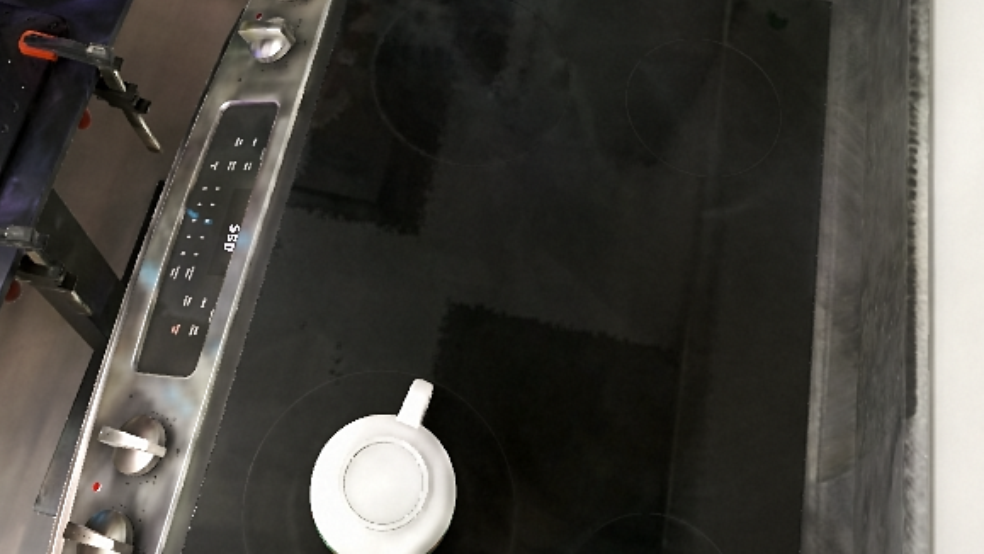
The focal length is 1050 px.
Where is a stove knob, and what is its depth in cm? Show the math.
Pixel: (130, 457)
Edges: (110, 453), (164, 437)
Apparent size = sqrt((164 - 110)^2 + (453 - 437)^2) = 56 px
Real size: about 5.2 cm
Depth = focal length * real size / apparent size = 1050 * 5.2 / 56 = 97.5 cm
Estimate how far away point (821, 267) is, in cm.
101.4
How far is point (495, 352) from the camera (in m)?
0.96
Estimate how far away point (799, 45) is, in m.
1.11
